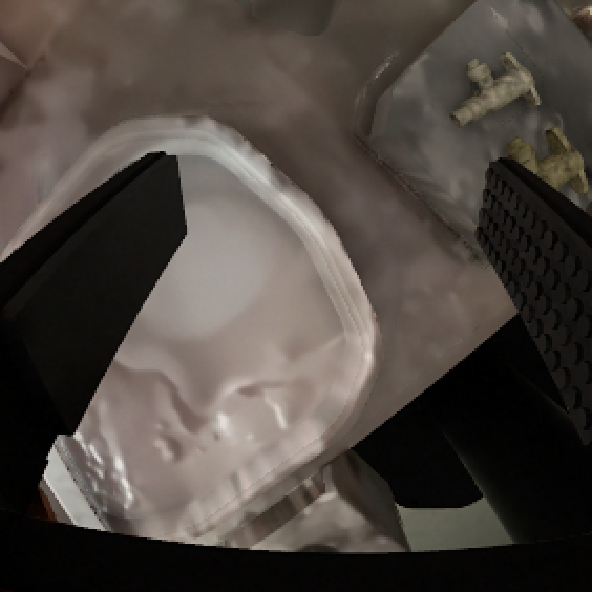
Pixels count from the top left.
Query: how far do I still have to push forward to be even with the yellowish fitting at column 563, row 168
Tell me briefly.
Result: Around 10.3 cm to go.
Query: Gripper tips nearest to the spot at column 297, row 221 or the spot at column 297, row 15? Tell me briefly.
Result: The spot at column 297, row 221 is the closer one.
Query: Would the spot at column 97, row 450 remain out ahead of the end effector after it moves 5 cm forward? Answer yes or no.
Result: no
Query: How far should you strafe to line up with the yellowish fitting at column 563, row 168? Tell me briefly.
Result: Estimate: 12.0 cm to the right.
Query: Which way is the spot at column 97, row 450 from the fingertips, left or right, and how far? Tell me briefly.
Result: My estimate is 13.2 cm to the left.
